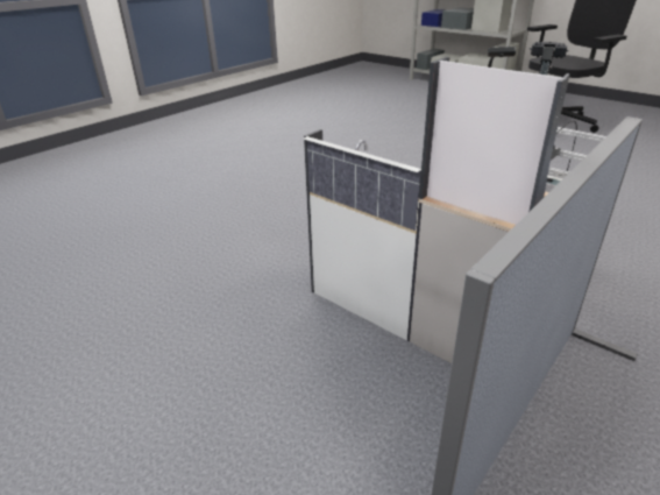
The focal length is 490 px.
* **the spot at 318,271 depth:** 203 centimetres
* **measured depth of the spot at 263,326:** 194 centimetres
* **the spot at 183,340 minus the spot at 437,129 depth:** 46 centimetres
